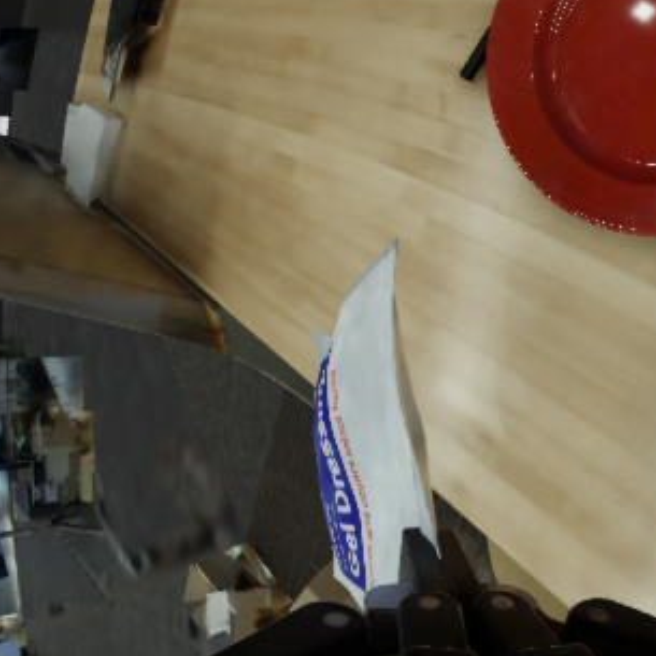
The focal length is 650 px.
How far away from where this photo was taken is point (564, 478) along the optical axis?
1.462 feet

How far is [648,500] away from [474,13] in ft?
1.32

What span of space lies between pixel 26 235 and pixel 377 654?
2.600ft

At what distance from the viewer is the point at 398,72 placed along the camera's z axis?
1.863 feet

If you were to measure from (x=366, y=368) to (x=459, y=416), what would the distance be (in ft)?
1.16

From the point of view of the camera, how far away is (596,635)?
102mm

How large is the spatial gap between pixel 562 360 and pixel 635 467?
0.09 meters

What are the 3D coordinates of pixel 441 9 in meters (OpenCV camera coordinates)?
(0.099, -0.281, 0.526)

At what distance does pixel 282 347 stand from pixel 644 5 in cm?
48.8

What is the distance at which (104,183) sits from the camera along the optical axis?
109.9 cm

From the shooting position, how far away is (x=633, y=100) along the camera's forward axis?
396 mm

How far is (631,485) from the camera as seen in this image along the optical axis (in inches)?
15.91

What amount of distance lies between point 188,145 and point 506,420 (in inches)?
23.56

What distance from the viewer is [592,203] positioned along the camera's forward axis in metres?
0.41

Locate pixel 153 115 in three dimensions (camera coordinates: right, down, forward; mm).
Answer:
(-264, -334, 956)

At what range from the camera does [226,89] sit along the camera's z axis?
0.79 m

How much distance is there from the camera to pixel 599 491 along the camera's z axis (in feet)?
1.39

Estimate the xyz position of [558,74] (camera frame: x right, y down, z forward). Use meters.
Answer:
(0.168, -0.191, 0.441)
